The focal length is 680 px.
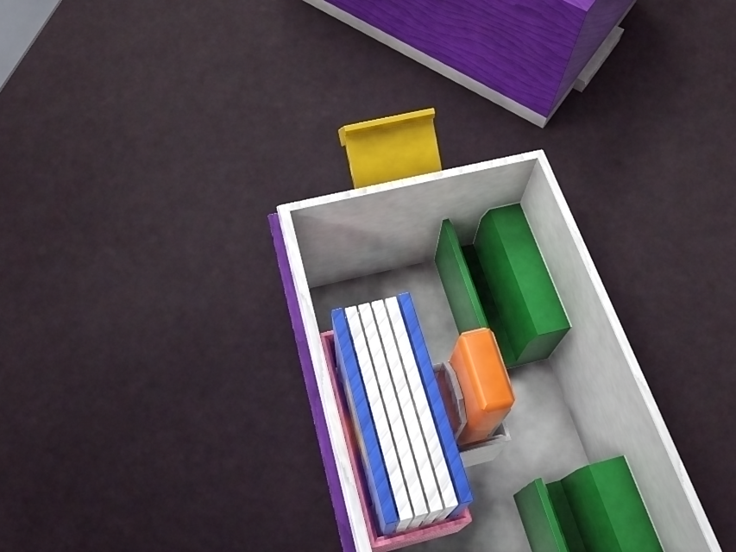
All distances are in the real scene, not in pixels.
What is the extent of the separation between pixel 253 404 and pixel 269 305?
1.73 inches

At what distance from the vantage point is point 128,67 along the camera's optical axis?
0.36 meters

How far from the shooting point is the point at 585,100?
1.148ft

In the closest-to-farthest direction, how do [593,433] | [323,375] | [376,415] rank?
1. [376,415]
2. [323,375]
3. [593,433]

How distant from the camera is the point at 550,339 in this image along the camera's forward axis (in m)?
0.26

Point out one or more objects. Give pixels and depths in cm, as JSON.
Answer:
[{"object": "white blue block", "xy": [399, 481], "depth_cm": 17.7}]

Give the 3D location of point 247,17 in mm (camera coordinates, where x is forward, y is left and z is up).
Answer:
(373, 66, 141)

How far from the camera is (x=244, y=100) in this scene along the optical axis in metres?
0.35

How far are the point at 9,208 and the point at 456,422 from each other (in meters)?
0.24

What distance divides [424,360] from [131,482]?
0.472 feet

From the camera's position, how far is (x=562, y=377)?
27.4 cm

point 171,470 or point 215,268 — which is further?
point 215,268

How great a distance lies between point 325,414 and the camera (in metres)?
0.21

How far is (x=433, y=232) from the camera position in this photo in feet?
0.92

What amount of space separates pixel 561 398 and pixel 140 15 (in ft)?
0.96

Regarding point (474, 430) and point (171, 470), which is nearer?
point (474, 430)

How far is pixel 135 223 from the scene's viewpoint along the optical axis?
316mm

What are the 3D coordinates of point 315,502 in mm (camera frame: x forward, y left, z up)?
(264, 20, -87)
